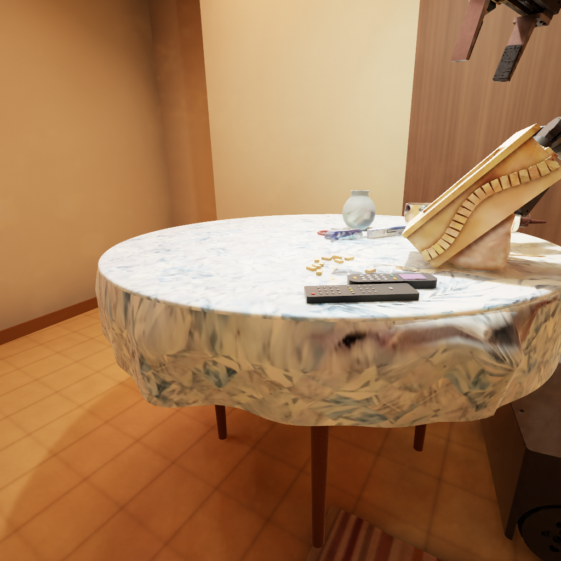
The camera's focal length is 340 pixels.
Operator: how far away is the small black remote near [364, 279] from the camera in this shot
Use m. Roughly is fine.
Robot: 0.53
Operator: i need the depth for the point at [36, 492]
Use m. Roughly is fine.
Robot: 1.04
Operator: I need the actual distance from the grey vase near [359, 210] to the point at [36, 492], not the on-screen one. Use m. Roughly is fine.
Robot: 1.32
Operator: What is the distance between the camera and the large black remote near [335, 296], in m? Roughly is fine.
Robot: 0.47
